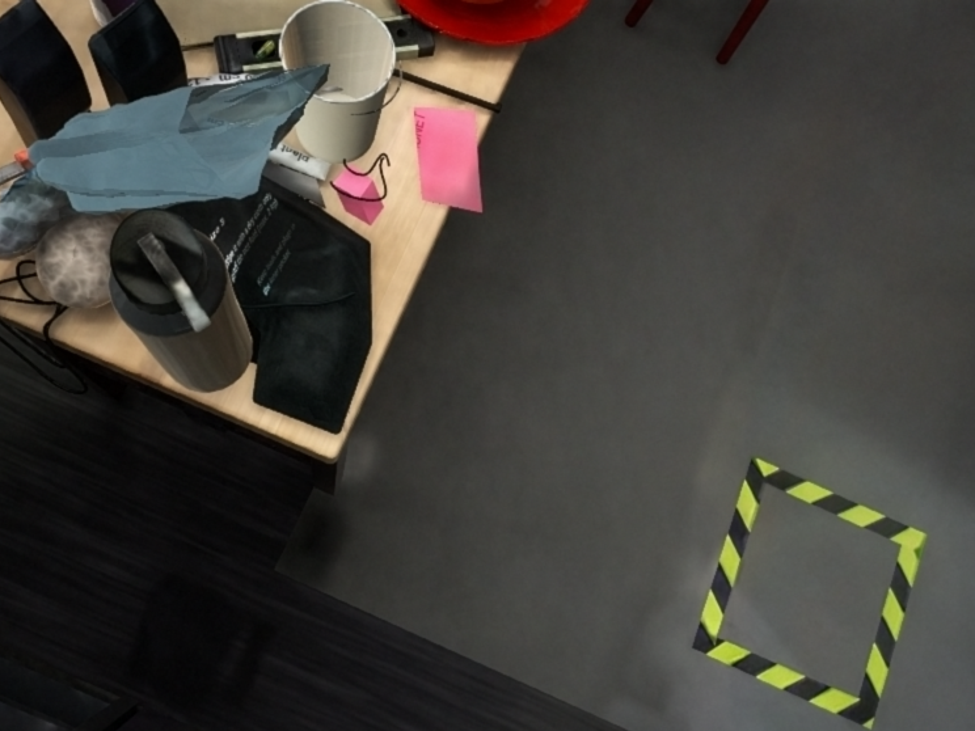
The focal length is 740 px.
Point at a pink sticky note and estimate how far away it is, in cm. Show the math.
Position in the image: (451, 160)
Edges: (444, 108), (451, 206)
Span in pixels = √((451 − 444)² + (206 − 108)²) = 98 px
Real span ≈ 10.4 cm
Depth = focal length × real span / span in pixels = 740 × 10.4 / 98 = 78.5 cm
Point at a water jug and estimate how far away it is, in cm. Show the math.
Position in the image: (212, 358)
Edges: (145, 346), (229, 275)
Span in pixels = √((229 − 145)² + (346 − 275)²) = 110 px
Real span ≈ 8.3 cm
Depth = focal length × real span / span in pixels = 740 × 8.3 / 110 = 55.8 cm
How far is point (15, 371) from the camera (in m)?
1.62
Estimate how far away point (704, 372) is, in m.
1.83
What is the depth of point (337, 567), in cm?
163.0
